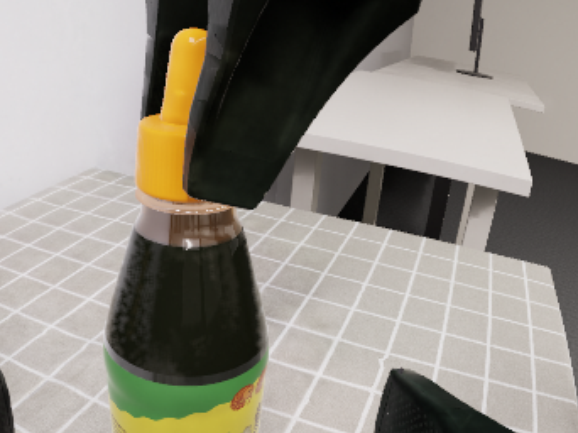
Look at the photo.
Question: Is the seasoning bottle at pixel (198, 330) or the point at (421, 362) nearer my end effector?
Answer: The seasoning bottle at pixel (198, 330)

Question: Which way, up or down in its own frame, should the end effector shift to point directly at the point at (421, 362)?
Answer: Down

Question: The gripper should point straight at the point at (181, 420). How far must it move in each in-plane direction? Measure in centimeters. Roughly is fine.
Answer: Left: 0 centimetres, down: 3 centimetres

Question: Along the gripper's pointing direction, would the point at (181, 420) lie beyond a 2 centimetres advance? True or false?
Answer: True

